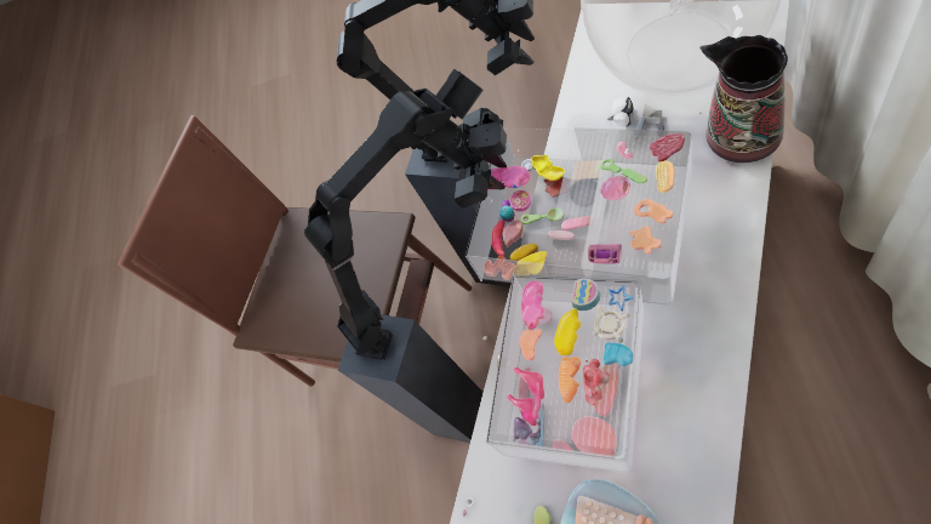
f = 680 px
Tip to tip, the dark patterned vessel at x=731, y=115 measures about 256 mm.
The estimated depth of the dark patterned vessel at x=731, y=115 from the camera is 1310 mm.
